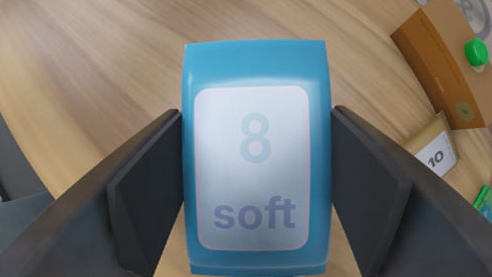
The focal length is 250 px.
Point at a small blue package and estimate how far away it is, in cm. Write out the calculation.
Location: (265, 220)
Edge pixels: (182, 158), (331, 158)
Apparent size = 331 - 182 = 149 px
True size ≈ 5.0 cm
Distance = focal length * true size / apparent size = 250 * 5.0 / 149 = 8.4 cm
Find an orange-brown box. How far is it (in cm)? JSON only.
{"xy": [470, 108], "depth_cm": 18.6}
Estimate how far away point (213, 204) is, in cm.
7.9
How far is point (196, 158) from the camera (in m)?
0.080
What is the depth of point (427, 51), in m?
0.208
